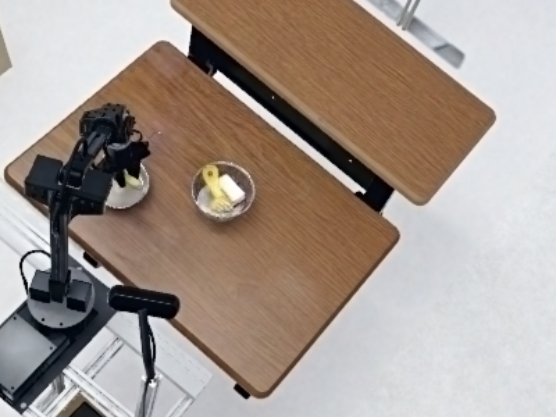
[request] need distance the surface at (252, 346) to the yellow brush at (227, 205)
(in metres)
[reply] 0.26m
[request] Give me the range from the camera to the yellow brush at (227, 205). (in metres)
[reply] 1.66m
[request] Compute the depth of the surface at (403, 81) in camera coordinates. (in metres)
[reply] 1.70m
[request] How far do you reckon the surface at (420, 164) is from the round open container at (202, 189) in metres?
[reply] 0.40m
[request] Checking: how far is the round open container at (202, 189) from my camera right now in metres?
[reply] 1.69m
